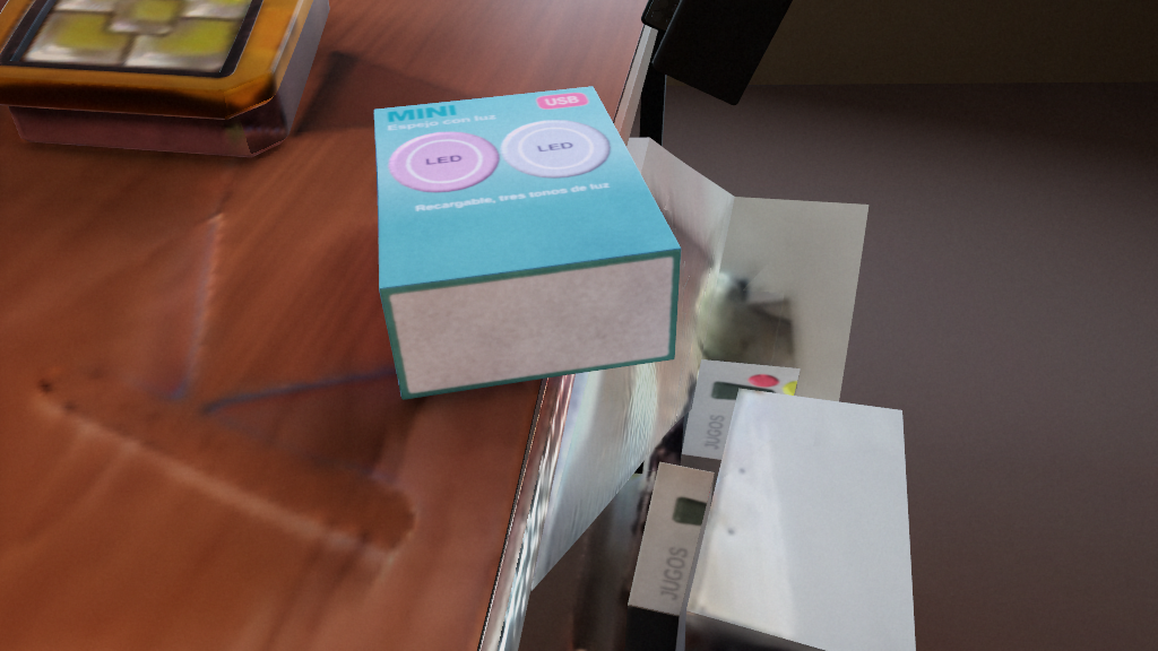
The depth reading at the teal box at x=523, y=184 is 30 cm.
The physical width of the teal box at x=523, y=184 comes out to 9 cm.
